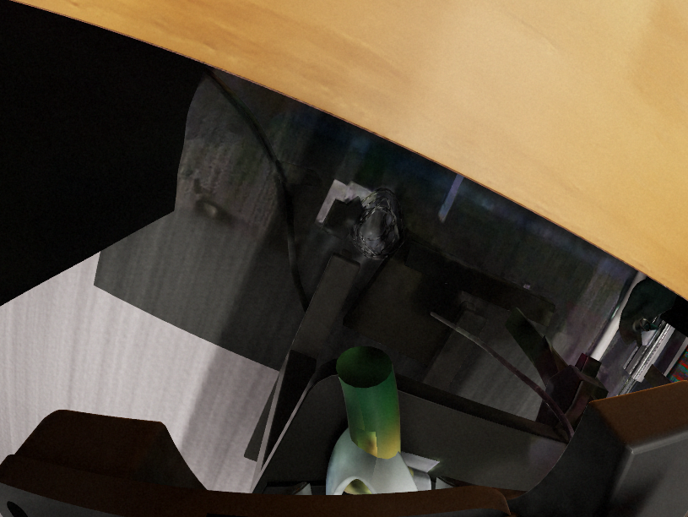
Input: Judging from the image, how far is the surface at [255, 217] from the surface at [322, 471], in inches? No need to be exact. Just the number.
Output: 34
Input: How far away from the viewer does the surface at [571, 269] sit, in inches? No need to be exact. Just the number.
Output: 42
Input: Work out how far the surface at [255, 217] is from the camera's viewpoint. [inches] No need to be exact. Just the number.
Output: 41
